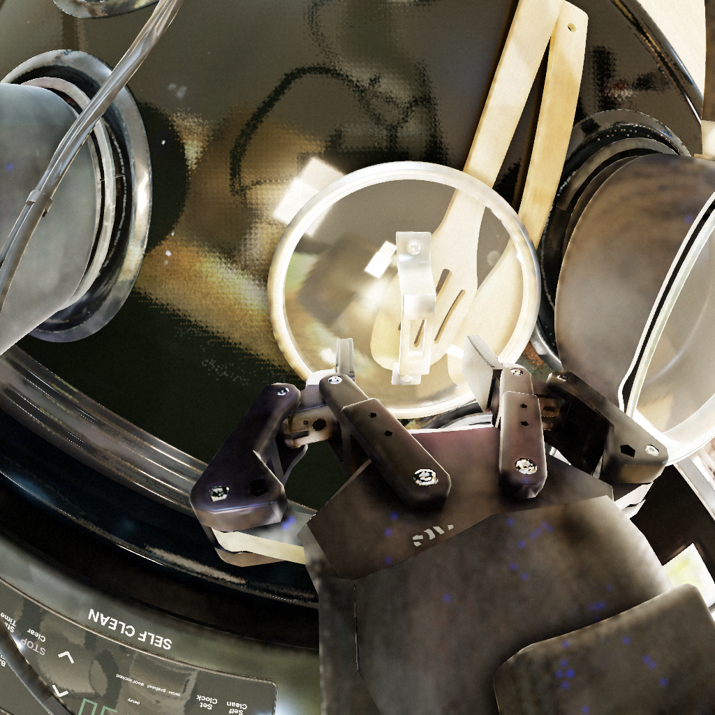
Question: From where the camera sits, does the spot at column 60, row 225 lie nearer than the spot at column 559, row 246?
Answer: yes

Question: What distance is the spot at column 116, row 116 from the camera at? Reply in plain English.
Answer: The depth at the spot at column 116, row 116 is 0.149 m.

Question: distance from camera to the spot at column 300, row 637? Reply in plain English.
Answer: The spot at column 300, row 637 lies at roughly 0.278 m from the camera.

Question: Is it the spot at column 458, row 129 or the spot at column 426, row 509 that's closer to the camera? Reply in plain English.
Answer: Comparing the spot at column 458, row 129 with the spot at column 426, row 509, the nearer to the camera is the spot at column 426, row 509.

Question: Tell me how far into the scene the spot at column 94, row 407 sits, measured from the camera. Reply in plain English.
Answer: The spot at column 94, row 407 appears at a camera distance of 0.257 m.

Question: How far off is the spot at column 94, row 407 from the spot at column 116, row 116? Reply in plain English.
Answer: The direct distance between the spot at column 116, row 116 and the spot at column 94, row 407 works out to 0.244 m.

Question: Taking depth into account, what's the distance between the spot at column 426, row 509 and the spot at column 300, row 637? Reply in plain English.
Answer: From the spot at column 426, row 509 to the spot at column 300, row 637 it is 0.336 m.

